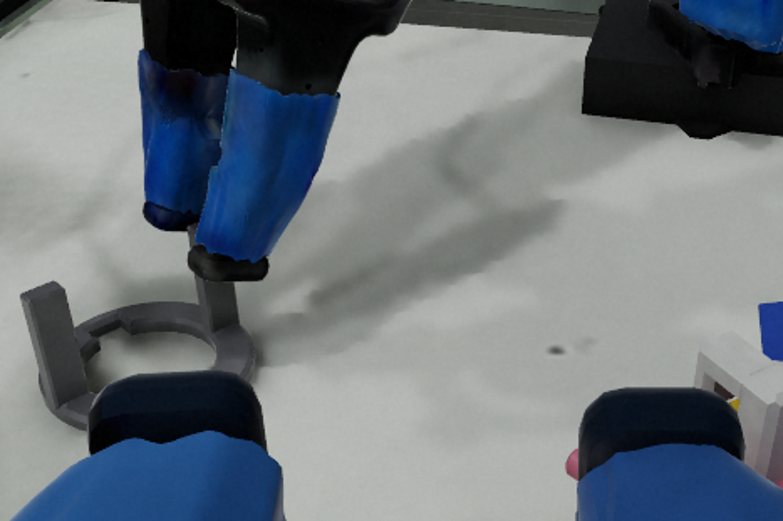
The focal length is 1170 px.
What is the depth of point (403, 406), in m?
0.284
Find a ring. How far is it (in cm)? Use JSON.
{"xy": [217, 325], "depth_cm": 29.5}
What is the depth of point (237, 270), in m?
0.267
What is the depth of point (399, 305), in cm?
31.8
